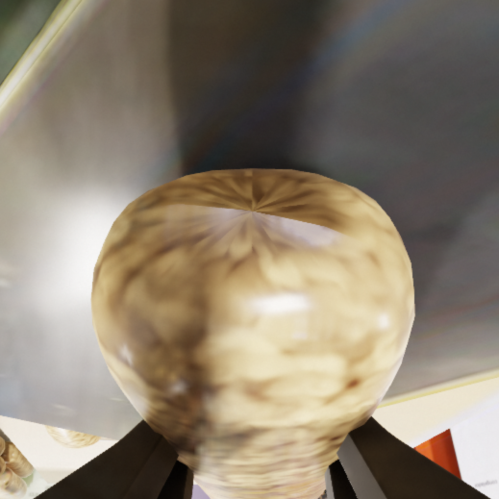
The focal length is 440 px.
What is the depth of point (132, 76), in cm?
6.5
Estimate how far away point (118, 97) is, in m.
0.07
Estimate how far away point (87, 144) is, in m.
0.07
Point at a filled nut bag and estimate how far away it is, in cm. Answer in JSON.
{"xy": [247, 375], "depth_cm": 5.3}
